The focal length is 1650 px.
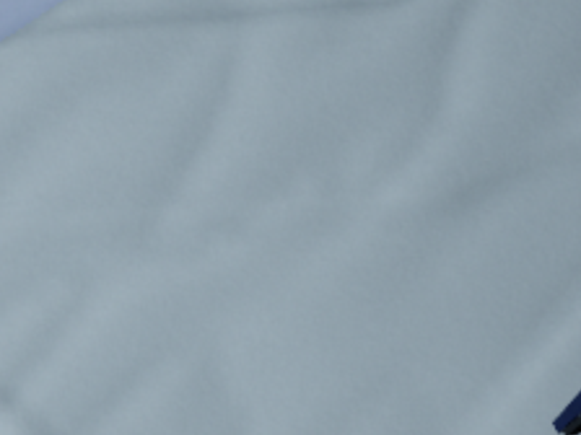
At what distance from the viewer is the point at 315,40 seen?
2.396ft

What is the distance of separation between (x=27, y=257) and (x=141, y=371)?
0.07m

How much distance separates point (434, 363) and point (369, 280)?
0.05 meters

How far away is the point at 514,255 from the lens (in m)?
0.68

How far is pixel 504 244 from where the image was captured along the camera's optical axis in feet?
2.25

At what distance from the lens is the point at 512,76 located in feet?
2.31

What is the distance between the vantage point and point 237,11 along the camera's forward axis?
0.75 metres

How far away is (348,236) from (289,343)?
5.2 centimetres

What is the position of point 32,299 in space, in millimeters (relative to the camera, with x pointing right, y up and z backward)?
(-111, -35, -726)

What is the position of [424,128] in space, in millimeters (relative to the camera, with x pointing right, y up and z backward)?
(57, 39, -708)

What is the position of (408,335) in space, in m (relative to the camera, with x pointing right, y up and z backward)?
(0.049, -0.049, -0.684)

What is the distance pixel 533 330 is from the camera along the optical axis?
67.4 cm

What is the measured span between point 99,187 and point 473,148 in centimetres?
16.4

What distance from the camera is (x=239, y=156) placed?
721 millimetres

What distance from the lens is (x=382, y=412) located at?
67.7 cm

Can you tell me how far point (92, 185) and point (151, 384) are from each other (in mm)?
93

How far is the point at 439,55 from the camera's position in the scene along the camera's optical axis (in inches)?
28.19
